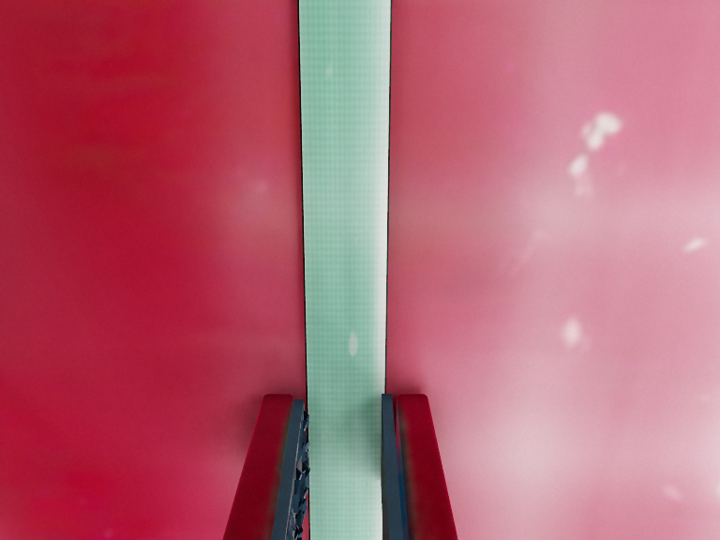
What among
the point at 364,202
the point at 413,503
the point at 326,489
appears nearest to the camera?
the point at 413,503

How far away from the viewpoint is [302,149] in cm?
14.2

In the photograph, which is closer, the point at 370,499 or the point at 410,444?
the point at 410,444

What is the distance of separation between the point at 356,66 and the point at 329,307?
0.044 metres

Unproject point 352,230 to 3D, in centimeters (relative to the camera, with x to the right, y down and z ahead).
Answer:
(-0.1, -0.7, 14.7)

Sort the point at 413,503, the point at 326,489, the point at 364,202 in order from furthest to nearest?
the point at 326,489, the point at 364,202, the point at 413,503

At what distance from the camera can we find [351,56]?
136 mm

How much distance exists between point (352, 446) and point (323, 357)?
0.81 inches

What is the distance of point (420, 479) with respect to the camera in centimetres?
13.1

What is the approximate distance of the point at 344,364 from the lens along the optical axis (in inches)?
6.14

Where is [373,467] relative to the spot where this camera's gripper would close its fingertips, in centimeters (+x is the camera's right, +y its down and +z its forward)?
(0.6, 0.7, 0.3)

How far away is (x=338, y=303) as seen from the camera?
0.497 feet

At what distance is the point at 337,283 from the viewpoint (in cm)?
15.0

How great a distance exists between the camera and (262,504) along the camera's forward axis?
0.125 m

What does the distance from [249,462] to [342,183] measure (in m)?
0.051

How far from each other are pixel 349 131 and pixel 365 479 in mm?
71

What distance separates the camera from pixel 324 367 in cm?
15.6

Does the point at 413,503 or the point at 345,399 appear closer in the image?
the point at 413,503

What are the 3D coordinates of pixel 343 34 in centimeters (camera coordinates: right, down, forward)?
(-0.3, -3.9, 13.5)

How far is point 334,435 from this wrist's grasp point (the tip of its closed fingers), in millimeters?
2

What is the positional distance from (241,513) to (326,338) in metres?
0.041

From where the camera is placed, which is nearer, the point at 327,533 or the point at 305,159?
the point at 305,159

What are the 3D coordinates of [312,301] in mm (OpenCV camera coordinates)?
(-9, 6, 152)

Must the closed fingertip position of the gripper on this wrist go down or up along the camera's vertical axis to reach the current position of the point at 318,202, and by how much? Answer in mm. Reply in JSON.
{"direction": "up", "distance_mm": 46}

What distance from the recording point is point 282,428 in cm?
14.6
